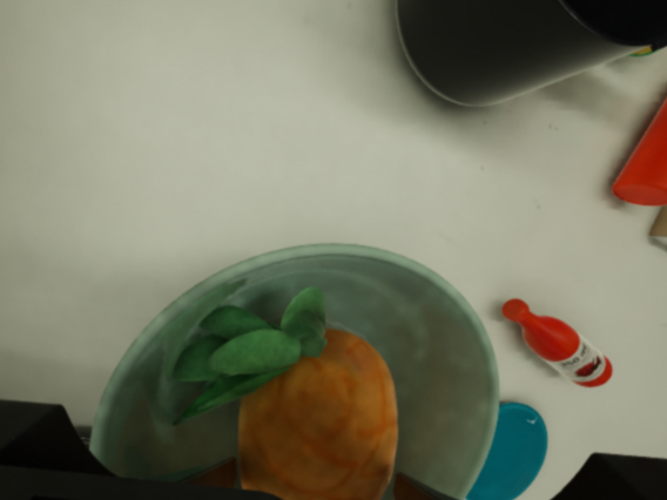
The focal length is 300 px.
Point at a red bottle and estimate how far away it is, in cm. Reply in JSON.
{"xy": [591, 370], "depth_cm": 22.9}
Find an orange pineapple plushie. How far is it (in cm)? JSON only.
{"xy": [328, 394], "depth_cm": 12.0}
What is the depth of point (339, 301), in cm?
18.3
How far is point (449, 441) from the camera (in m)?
0.155
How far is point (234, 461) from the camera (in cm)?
13.6
